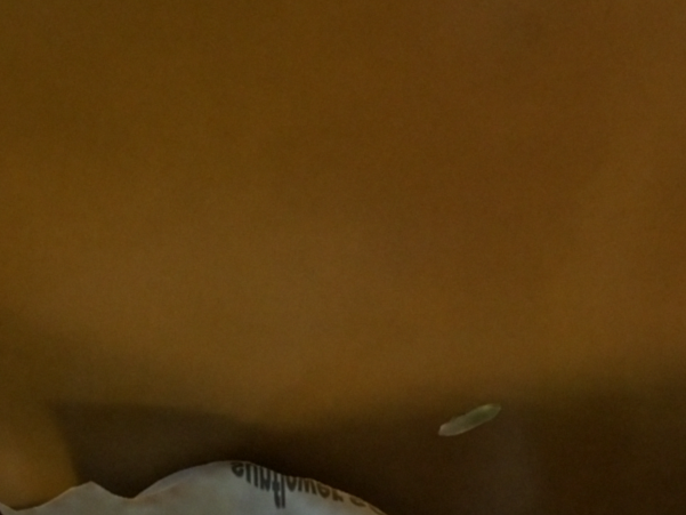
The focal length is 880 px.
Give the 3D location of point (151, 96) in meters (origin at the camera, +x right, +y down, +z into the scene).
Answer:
(-0.017, -0.014, 0.076)

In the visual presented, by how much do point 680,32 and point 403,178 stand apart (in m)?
0.027

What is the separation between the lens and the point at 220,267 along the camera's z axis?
88 millimetres

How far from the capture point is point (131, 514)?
0.299ft

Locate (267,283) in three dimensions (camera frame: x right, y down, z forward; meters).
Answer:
(-0.008, 0.003, 0.089)

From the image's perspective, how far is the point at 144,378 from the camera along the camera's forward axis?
96 millimetres

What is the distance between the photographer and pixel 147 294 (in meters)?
0.089

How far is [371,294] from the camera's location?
0.091 m

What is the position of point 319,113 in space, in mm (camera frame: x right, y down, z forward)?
(-2, -13, 79)

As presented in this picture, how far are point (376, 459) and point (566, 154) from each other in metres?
0.043

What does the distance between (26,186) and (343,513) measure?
4.5cm

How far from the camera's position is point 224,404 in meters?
0.099

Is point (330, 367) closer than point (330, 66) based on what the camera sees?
No

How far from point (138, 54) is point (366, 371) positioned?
4.3cm

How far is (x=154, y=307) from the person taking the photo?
0.090m

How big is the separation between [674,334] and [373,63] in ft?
0.148

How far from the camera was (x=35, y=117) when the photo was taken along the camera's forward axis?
0.077m

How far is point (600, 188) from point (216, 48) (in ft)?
0.126

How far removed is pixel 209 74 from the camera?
0.248 feet
